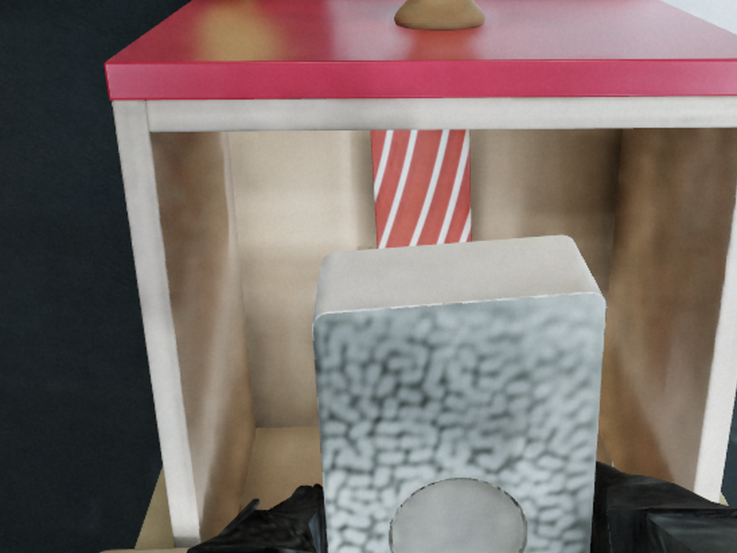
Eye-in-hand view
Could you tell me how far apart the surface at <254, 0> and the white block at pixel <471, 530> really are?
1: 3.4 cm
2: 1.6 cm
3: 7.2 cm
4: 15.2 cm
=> 4
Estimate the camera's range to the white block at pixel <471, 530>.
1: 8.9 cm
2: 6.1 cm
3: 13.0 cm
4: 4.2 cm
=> 3
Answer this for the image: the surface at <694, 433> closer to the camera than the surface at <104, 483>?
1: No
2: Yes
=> 2
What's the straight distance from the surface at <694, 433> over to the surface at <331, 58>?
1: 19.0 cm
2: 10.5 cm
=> 2
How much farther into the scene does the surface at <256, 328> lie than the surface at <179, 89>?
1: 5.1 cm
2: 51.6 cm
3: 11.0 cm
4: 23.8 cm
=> 3
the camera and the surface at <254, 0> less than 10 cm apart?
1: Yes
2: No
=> 2
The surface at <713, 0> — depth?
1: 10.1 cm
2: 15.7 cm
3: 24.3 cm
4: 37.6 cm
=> 3
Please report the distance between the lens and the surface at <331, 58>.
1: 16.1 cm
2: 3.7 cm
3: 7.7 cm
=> 1
